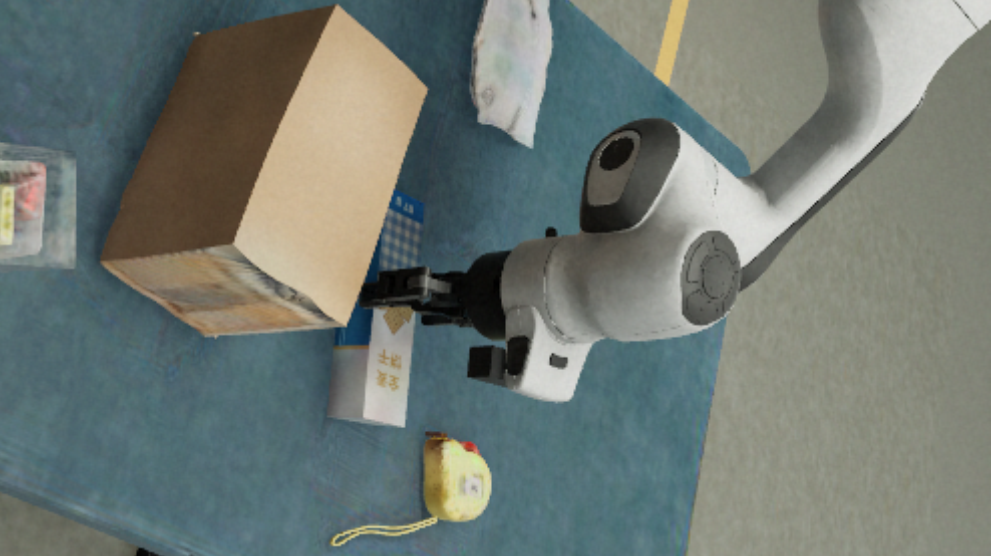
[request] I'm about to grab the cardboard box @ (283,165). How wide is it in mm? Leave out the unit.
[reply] 205
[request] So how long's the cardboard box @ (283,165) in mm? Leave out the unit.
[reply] 290
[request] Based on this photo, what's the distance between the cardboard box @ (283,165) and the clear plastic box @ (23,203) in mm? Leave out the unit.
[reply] 199
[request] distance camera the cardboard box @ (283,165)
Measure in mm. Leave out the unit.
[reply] 1148
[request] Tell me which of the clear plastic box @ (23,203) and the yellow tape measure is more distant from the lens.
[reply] yellow tape measure
